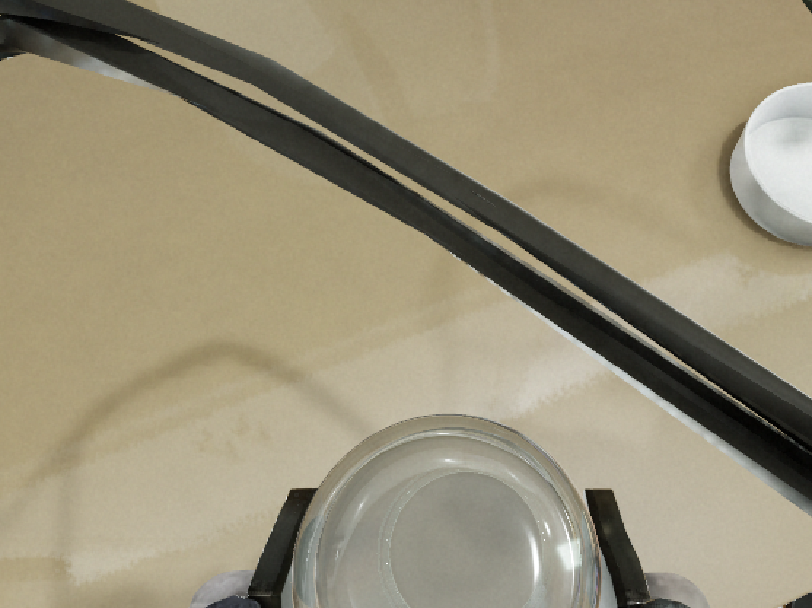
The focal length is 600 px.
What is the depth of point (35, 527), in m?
0.241
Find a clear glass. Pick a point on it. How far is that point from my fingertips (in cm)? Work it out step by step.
Where the fingertips would meet: pixel (453, 505), depth ~ 15.7 cm
Clear glass: pixel (500, 583), depth ~ 11.0 cm
Forward = object depth - fingertip depth = 11.0 - 15.7 = -4.7 cm
Right of the fingertips ~ 1.0 cm
Down from the fingertips ~ 0.2 cm
Distance = sqrt(forward**2 + right**2 + down**2) = sqrt((-4.7)**2 + 1.0**2 + 0.2**2) = 4.8 cm
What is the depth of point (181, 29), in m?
0.069
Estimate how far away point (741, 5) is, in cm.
32.0
